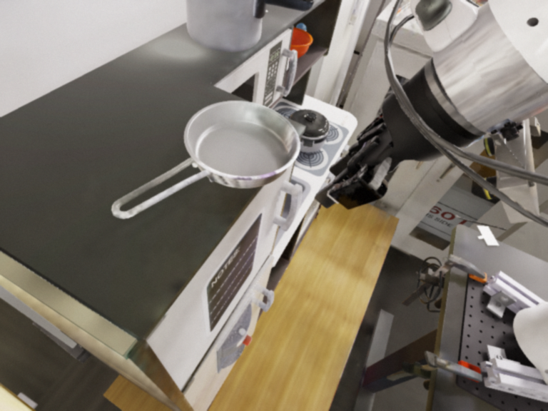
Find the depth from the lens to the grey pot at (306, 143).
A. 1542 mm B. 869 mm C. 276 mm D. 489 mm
B
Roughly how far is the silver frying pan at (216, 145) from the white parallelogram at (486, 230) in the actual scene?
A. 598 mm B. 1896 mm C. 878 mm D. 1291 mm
C
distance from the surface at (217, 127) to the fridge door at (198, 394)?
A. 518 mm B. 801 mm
A
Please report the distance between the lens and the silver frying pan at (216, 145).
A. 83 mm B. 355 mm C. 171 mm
B
